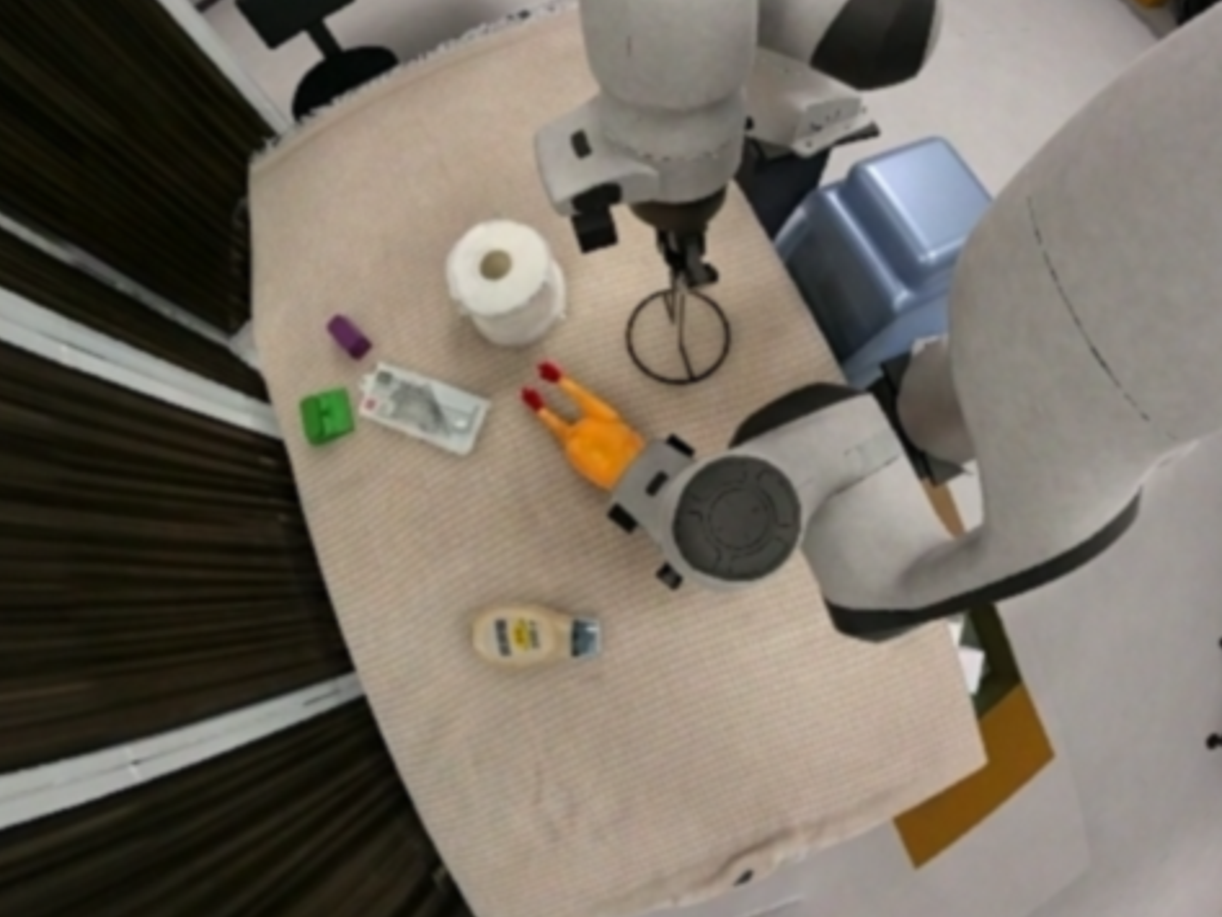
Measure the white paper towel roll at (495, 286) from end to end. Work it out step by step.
True span ≈ 11.9 cm
Opposite edges: (460, 304), (552, 258)
Apparent span = sqrt((552 - 460)^2 + (304 - 258)^2) = 103 px
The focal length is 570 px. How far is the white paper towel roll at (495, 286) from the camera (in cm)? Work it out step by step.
Distance = focal length * true span / apparent span = 570 * 11.9 / 103 = 65.9 cm
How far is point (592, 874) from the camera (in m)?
0.595
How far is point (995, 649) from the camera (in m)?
1.013
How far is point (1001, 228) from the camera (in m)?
0.139
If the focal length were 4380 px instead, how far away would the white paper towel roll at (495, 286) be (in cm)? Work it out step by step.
Distance = focal length * true span / apparent span = 4380 * 11.9 / 103 = 506.0 cm
